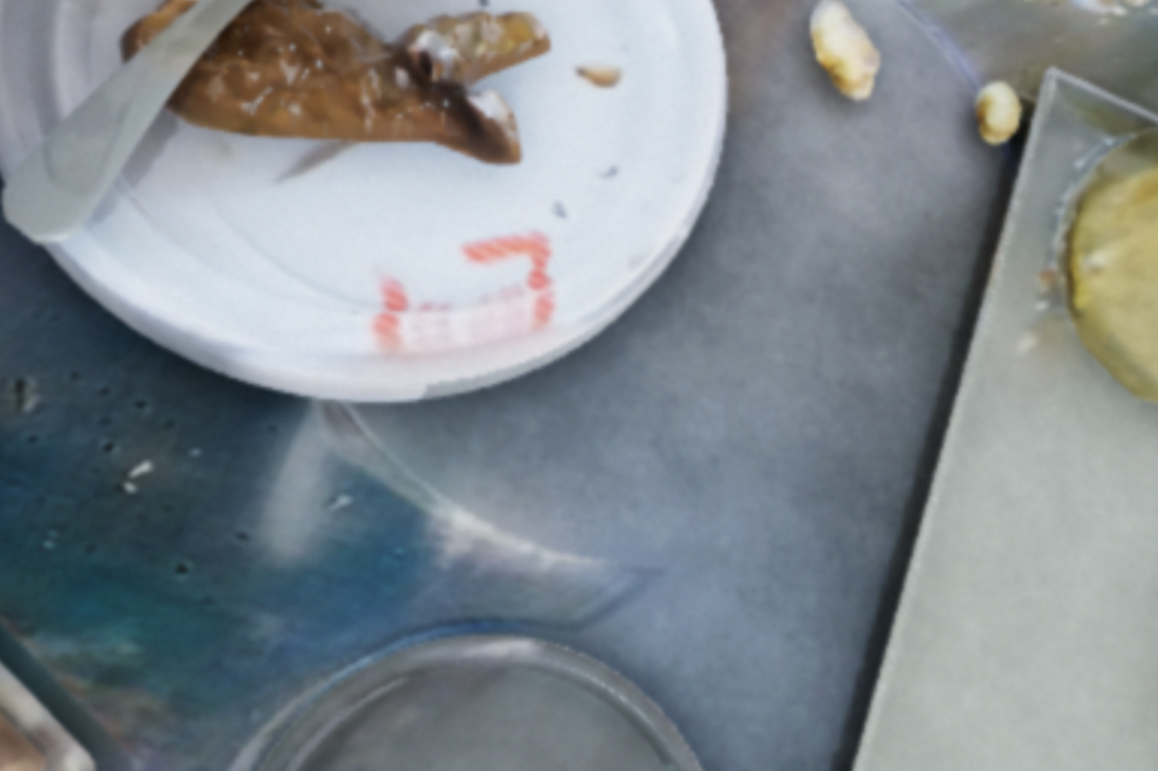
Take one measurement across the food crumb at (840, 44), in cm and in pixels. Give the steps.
Physical size ≈ 2.6 cm
Edges: (816, 8), (870, 89)
Apparent size = √((870 − 816)² + (89 − 8)²) = 97 px
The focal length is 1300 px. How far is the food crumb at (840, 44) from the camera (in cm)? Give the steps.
Depth = focal length × physical size ÷ apparent size = 1300 × 2.6 ÷ 97 = 34.8 cm
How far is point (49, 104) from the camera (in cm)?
29.1
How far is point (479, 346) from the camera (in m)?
0.299
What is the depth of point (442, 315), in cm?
30.0
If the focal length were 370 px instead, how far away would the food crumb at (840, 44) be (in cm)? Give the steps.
Depth = focal length × physical size ÷ apparent size = 370 × 2.6 ÷ 97 = 9.9 cm
